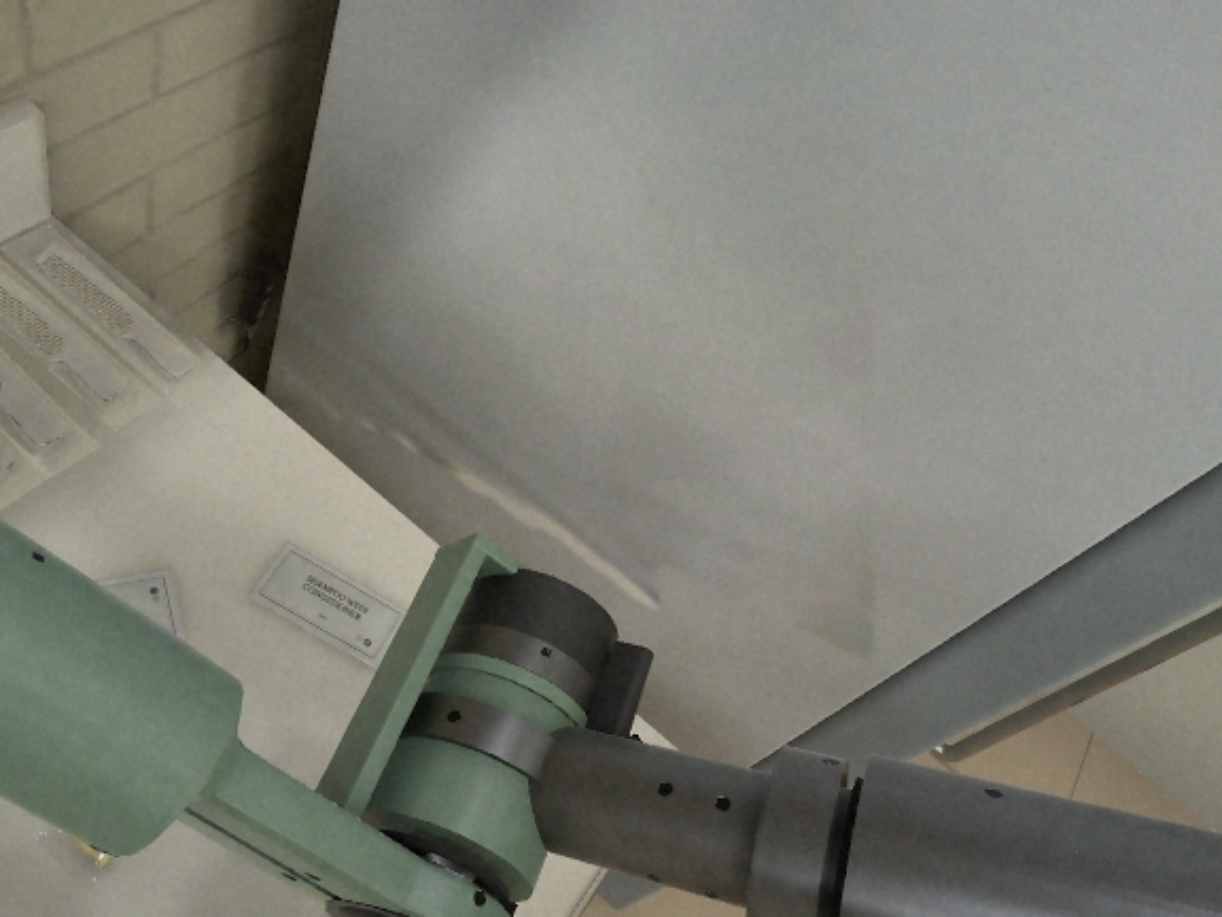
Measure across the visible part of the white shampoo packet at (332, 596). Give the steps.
True size: about 4.5 cm
Edge pixels: (312, 632), (345, 574)
Apparent size = sqrt((345 - 312)^2 + (632 - 574)^2) = 67 px
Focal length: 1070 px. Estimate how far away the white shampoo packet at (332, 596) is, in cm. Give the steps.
Distance from the camera = focal length * true size / apparent size = 1070 * 4.5 / 67 = 71.9 cm
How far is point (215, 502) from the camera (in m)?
0.703
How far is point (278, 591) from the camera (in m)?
0.681
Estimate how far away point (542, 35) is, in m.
0.693
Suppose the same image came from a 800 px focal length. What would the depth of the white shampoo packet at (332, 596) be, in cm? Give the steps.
Distance from the camera = focal length * true size / apparent size = 800 * 4.5 / 67 = 53.7 cm
